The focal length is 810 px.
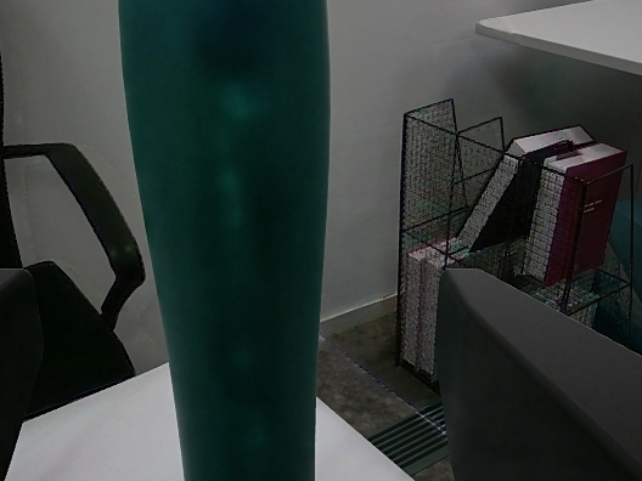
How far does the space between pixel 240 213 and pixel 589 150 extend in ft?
4.716

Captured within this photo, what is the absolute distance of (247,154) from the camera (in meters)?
0.086

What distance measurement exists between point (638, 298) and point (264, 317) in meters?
1.925

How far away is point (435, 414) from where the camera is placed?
1.679 metres

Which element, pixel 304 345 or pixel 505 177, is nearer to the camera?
pixel 304 345

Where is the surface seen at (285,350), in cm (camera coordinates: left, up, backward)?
(0.5, -1.4, -10.2)

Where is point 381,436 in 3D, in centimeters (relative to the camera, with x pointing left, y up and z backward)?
(-12.0, -39.3, -162.4)

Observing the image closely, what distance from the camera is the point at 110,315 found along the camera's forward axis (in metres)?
1.162

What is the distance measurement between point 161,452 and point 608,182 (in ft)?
3.612

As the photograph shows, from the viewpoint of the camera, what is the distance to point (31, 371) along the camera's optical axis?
0.272 ft

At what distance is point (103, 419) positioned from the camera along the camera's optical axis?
1.967 ft

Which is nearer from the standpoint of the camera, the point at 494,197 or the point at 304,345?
the point at 304,345

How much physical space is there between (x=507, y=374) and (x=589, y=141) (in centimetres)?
151.4

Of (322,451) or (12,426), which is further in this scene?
(322,451)

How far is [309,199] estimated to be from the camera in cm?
9.4

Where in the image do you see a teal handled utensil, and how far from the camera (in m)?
[245,74], 0.082 m

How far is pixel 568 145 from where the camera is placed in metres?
1.414

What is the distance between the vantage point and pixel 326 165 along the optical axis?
0.315ft
